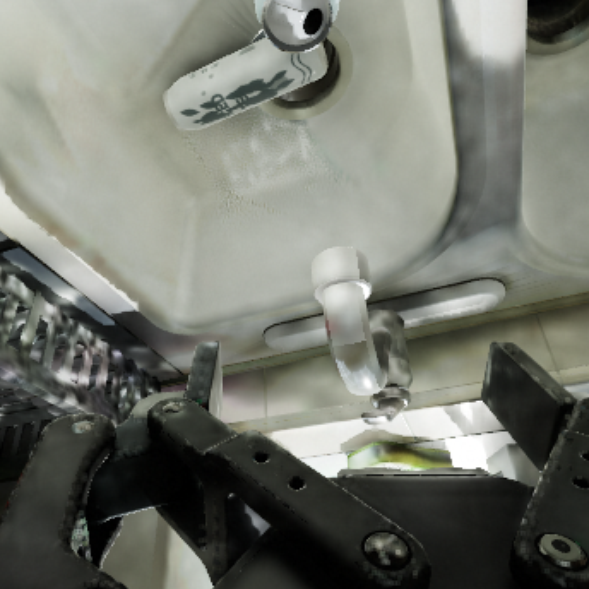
**Which is the closer of the two, the white can near x=262, y=62 or the faucet spout near x=346, y=338?**
the faucet spout

**Which is the closer of the two, the black dish rack near x=23, y=358 or the drink can near x=310, y=12?**
the drink can

**Which is the closer of the two, the faucet handle near x=399, y=399 or the surface at x=52, y=466?**
the surface at x=52, y=466

